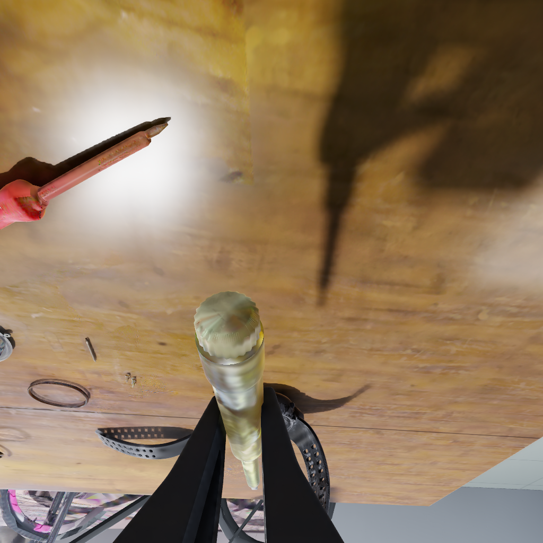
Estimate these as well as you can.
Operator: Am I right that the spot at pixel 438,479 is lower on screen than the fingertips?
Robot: Yes
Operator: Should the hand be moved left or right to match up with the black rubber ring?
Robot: Left
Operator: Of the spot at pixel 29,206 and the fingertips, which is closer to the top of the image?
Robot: The spot at pixel 29,206
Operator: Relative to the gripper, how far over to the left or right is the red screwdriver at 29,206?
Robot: Left 8.2 centimetres
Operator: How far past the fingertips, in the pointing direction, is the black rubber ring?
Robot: 10.6 centimetres
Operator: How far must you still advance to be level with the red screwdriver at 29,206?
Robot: 5.7 centimetres
